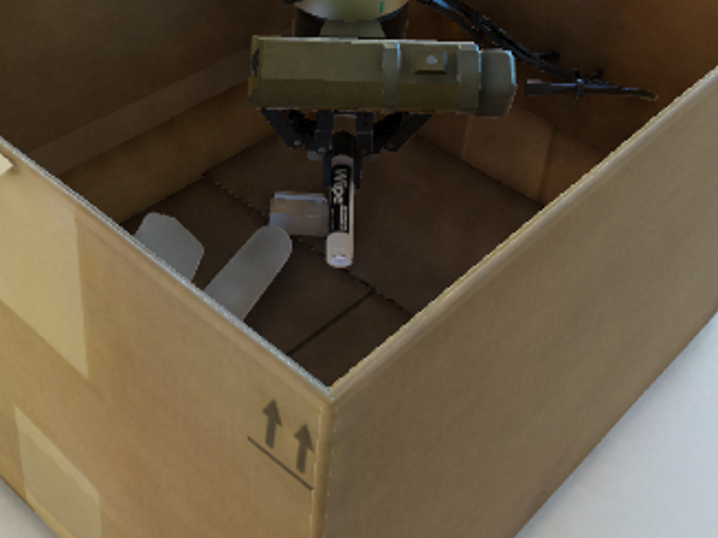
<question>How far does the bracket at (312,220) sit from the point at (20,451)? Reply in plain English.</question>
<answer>About 290 mm apart.</answer>
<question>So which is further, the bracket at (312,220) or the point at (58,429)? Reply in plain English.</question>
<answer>Probably the bracket at (312,220).</answer>
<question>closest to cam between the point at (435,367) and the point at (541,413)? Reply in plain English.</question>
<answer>The point at (435,367).</answer>
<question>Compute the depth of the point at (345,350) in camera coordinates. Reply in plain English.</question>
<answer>Roughly 712 mm from the viewpoint.</answer>
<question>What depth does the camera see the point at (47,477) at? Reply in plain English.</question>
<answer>556 mm.</answer>
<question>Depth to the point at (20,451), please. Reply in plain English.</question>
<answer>Roughly 565 mm from the viewpoint.</answer>
